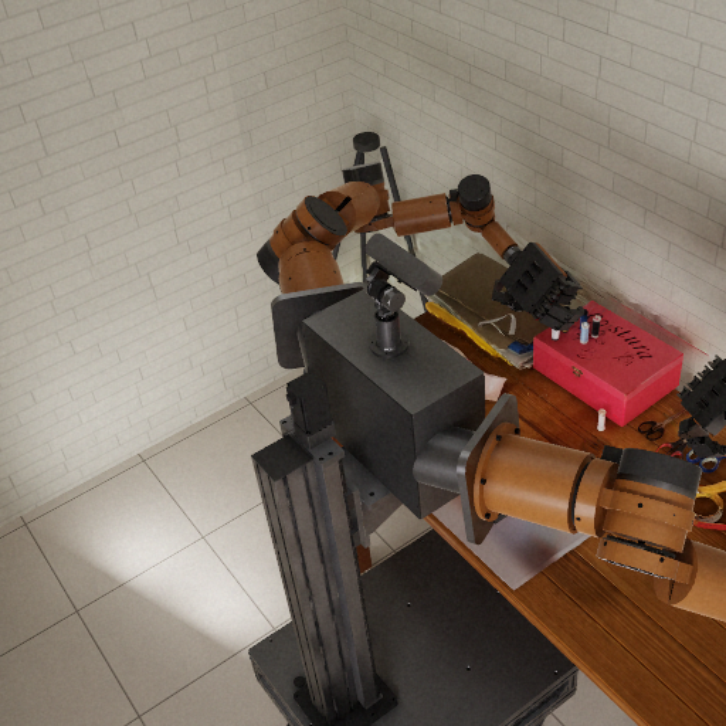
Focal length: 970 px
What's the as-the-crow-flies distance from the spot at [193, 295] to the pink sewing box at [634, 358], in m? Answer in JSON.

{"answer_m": 1.57}

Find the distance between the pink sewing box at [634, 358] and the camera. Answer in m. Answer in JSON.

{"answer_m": 2.38}

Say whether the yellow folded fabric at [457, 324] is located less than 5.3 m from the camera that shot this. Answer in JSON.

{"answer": true}

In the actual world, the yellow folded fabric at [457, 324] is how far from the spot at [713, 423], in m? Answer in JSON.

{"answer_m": 0.93}

